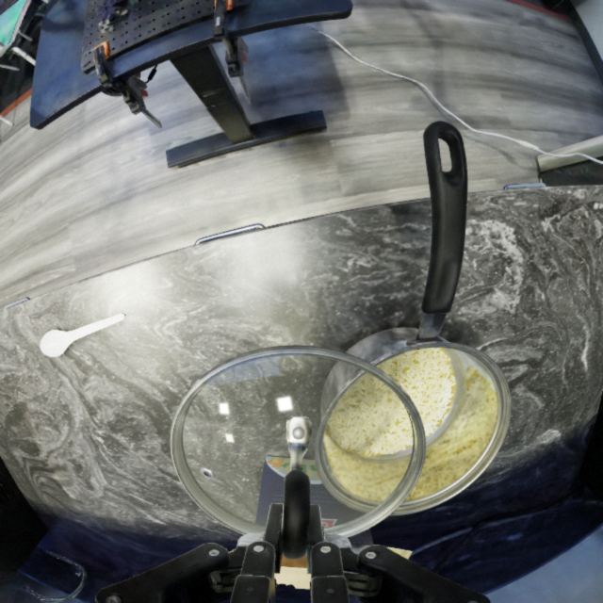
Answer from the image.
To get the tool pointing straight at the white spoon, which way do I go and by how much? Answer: left 12.5 inches, up 2.9 inches
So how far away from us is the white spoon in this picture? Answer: 12.1 inches
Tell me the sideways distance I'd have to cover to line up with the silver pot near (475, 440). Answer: right 7.0 inches
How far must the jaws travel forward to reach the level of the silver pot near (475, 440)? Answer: 4.5 inches
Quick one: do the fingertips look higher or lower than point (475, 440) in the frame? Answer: lower
